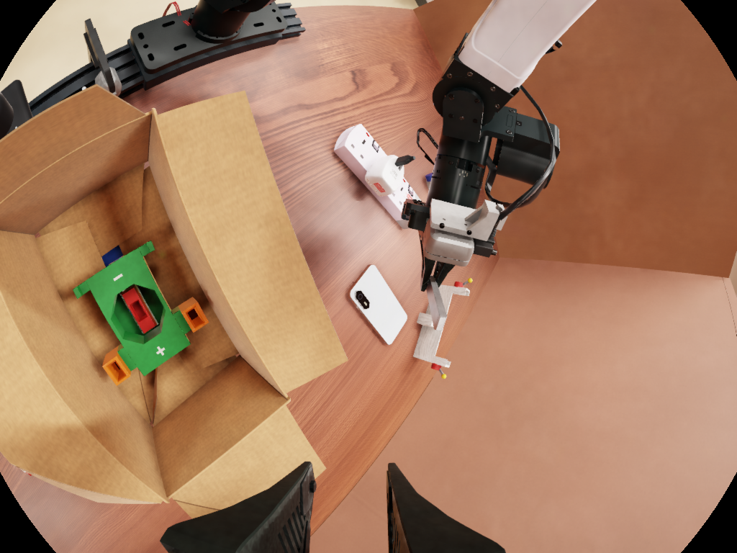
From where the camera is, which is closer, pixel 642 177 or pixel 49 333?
pixel 49 333

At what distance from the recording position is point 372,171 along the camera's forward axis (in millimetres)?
404

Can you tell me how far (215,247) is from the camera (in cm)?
16.3

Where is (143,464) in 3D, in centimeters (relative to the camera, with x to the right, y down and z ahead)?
(-18.0, 15.1, 14.4)

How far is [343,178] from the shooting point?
42.0 cm

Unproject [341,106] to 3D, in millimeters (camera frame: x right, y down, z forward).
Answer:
(-43, -271, 401)

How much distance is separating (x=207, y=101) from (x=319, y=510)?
25.63 inches

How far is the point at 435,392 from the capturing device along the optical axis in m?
0.61

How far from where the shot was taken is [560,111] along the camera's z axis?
48.1 centimetres

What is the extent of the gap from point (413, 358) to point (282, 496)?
21.25 inches

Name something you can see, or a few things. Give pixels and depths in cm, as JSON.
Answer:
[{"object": "phone", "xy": [363, 294], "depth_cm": 45.6}, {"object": "white charger plug adapter", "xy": [381, 173], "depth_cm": 39.3}]

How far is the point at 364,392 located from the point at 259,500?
450 mm

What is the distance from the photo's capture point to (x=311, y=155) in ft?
1.24

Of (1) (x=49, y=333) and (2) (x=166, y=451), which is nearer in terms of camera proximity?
(1) (x=49, y=333)

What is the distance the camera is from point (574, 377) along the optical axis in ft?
1.53

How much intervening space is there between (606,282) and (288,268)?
2.624 ft

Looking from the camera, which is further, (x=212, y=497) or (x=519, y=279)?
(x=519, y=279)

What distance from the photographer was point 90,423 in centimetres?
10.9
